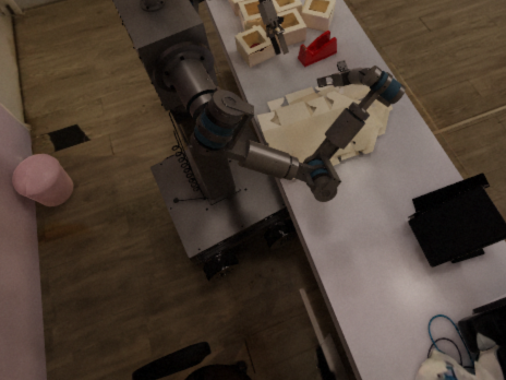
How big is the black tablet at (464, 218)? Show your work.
Real size ≈ 25.6 cm
Edge pixels: (417, 241), (494, 204)
Size in the image = √((494 - 417)² + (241 - 204)²) = 85 px
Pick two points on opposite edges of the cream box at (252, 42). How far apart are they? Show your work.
Real size ≈ 15.6 cm
Edge pixels: (246, 30), (262, 62)
Size in the image = √((262 - 246)² + (62 - 30)²) = 36 px
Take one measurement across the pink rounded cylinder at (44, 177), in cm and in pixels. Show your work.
Real size ≈ 24.9 cm
Edge pixels: (34, 199), (55, 158)
Size in the image = √((55 - 34)² + (199 - 158)²) = 46 px
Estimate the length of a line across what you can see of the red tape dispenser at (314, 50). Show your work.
Real size ≈ 18.7 cm
Edge pixels: (298, 59), (336, 39)
Size in the image = √((336 - 298)² + (59 - 39)²) = 43 px
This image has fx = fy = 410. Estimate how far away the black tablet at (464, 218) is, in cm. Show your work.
Distance = focal length · real size / size in the image = 410 · 25.6 / 85 = 123.5 cm
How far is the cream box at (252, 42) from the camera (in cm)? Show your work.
Distance = focal length · real size / size in the image = 410 · 15.6 / 36 = 177.7 cm
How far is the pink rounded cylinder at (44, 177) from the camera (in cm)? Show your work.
Distance = focal length · real size / size in the image = 410 · 24.9 / 46 = 221.9 cm
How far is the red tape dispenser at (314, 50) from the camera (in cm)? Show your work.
Distance = focal length · real size / size in the image = 410 · 18.7 / 43 = 178.3 cm
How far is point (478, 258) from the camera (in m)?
1.371
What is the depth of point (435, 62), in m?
2.899
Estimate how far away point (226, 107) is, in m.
0.928
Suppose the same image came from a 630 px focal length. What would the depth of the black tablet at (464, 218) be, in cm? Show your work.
Distance = focal length · real size / size in the image = 630 · 25.6 / 85 = 189.7 cm
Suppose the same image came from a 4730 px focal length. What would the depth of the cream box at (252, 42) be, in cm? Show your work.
Distance = focal length · real size / size in the image = 4730 · 15.6 / 36 = 2049.7 cm
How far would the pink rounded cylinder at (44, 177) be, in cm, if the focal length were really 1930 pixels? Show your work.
Distance = focal length · real size / size in the image = 1930 · 24.9 / 46 = 1044.7 cm
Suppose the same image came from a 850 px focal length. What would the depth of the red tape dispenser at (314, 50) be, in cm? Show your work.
Distance = focal length · real size / size in the image = 850 · 18.7 / 43 = 369.7 cm
